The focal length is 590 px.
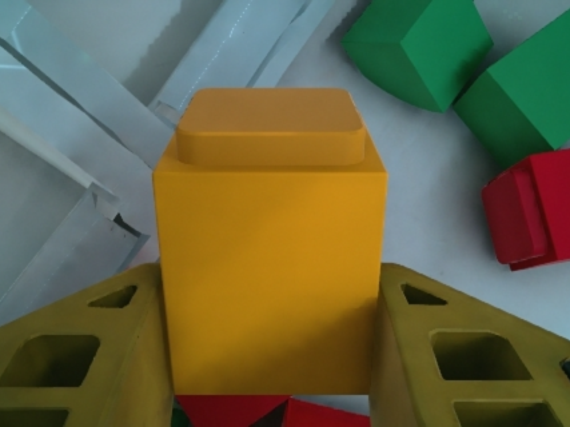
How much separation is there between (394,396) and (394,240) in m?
0.125

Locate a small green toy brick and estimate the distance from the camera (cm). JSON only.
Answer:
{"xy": [429, 68], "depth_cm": 18.7}

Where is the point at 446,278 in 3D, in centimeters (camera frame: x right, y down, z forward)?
(5.4, 2.2, 19.8)

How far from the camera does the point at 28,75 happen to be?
0.127 m

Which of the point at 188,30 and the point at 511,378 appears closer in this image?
the point at 511,378

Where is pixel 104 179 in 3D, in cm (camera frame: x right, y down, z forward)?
(-4.5, -0.9, 14.6)

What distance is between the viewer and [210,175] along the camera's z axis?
0.079 meters

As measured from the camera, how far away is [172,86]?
159 mm

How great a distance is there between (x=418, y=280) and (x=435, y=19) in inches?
4.75

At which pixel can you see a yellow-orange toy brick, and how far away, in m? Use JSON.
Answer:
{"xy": [282, 298], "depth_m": 0.087}

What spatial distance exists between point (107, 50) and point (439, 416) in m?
0.181

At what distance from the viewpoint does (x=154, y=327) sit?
0.086m

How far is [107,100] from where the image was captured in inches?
5.54

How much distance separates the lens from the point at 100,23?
0.207 meters

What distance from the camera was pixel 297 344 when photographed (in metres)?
0.091

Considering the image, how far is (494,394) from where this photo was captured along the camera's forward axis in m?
0.067

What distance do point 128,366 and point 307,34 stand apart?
134 mm

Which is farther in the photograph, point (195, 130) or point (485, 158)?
point (485, 158)

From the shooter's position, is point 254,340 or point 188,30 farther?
point 188,30
